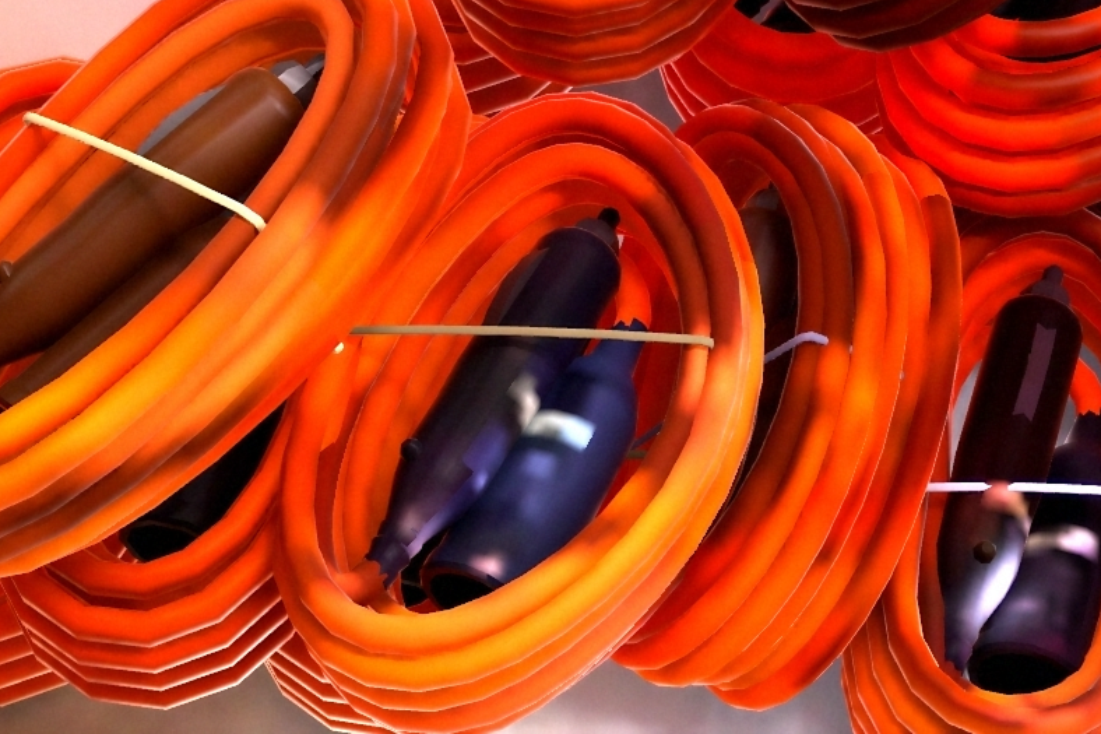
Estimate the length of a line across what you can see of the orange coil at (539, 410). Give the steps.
Physical size ≈ 13.5 cm
Edges: (347, 701), (704, 162)
Size in pixels = √((704 - 347)² + (701 - 162)²) = 647 px
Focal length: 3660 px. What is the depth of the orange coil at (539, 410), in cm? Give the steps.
Depth = focal length · physical size / size in pixels = 3660 · 13.5 / 647 = 76.4 cm
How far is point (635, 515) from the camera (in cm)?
71.4
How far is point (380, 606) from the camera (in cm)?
72.4
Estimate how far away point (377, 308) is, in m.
0.761
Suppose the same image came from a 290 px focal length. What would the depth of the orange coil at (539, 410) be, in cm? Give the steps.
Depth = focal length · physical size / size in pixels = 290 · 13.5 / 647 = 6.1 cm
